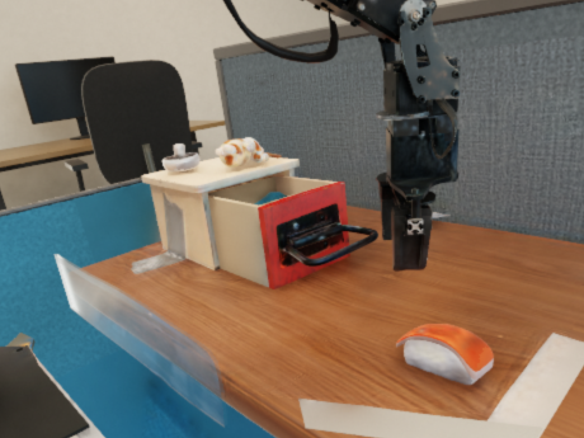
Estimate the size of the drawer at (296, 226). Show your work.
Real size ≈ 15.2 cm
Endpoints: (217, 246), (346, 214)
Size in pixels = √((346 − 217)² + (246 − 214)²) = 133 px
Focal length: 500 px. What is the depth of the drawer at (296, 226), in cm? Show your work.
Distance = focal length × real size ÷ size in pixels = 500 × 15.2 ÷ 133 = 57.1 cm
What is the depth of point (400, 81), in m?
0.331
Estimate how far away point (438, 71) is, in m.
0.327
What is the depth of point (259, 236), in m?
0.508
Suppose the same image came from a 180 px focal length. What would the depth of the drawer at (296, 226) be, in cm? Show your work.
Distance = focal length × real size ÷ size in pixels = 180 × 15.2 ÷ 133 = 20.6 cm
